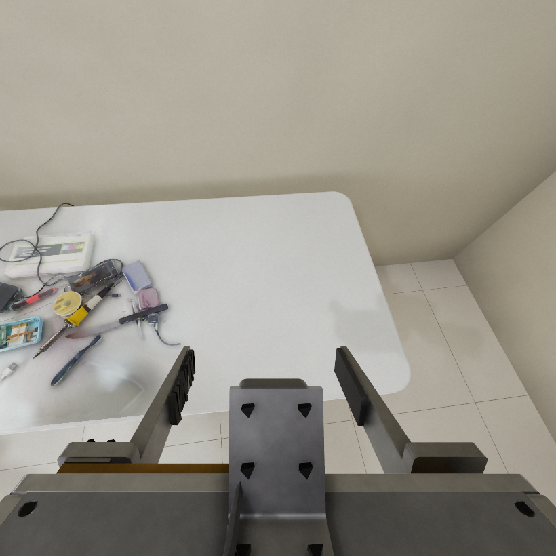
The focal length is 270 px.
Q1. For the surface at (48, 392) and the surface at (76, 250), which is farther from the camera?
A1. The surface at (76, 250).

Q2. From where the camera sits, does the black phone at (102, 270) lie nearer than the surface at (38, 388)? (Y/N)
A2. N.

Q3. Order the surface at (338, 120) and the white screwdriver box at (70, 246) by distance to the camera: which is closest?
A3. The white screwdriver box at (70, 246).

